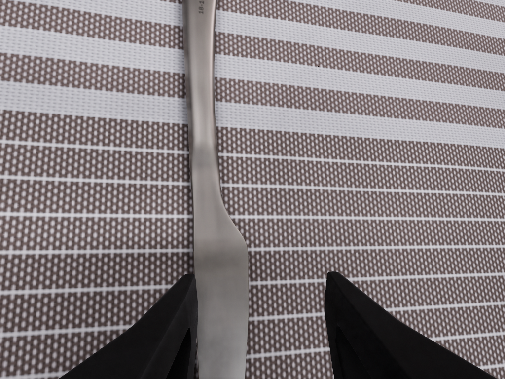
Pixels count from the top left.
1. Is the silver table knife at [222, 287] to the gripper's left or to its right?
Left
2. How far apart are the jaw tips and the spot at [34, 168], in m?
0.090 m
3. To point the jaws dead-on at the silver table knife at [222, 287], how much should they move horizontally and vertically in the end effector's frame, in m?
0.013 m to the left, then 0.019 m down
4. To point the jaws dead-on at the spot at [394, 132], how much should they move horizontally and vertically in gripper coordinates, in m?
0.066 m to the right, then 0.015 m up
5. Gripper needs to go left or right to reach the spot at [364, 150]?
Right
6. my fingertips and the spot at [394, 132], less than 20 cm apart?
Yes
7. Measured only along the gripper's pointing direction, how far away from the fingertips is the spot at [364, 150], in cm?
8.0 cm
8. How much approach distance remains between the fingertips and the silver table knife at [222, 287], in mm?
23 mm
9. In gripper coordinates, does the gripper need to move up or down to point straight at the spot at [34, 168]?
Up
